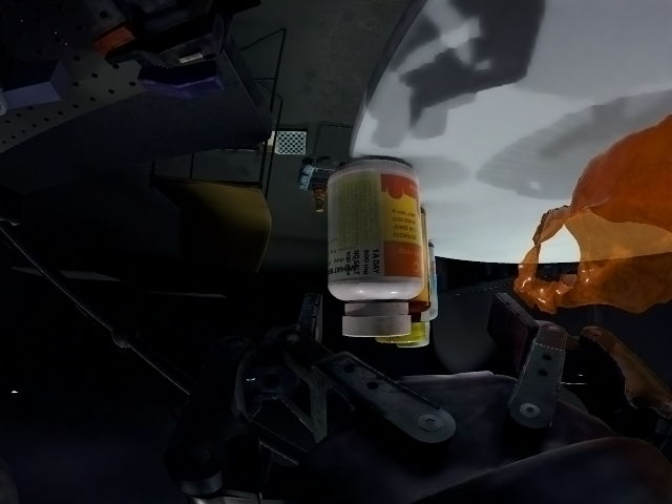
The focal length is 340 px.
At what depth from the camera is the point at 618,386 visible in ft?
0.25

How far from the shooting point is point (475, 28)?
84mm

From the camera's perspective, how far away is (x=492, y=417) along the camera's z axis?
0.238 feet

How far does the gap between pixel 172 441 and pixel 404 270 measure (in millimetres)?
136

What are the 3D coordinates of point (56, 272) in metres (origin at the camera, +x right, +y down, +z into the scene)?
(-0.465, 0.034, 0.429)

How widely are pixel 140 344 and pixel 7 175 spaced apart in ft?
1.18

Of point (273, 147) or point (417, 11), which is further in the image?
point (273, 147)

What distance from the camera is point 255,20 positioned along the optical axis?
1.14 m

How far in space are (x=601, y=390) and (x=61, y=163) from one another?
1.877ft

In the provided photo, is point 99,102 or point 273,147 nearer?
point 99,102

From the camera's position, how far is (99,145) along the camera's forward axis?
331 mm

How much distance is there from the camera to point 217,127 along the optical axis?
0.33 meters

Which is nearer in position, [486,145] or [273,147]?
[486,145]

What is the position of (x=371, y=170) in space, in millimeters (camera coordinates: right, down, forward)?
(19, -44, 179)

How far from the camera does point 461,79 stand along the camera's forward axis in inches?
4.35

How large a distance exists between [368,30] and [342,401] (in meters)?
1.49

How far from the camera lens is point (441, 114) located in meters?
0.14
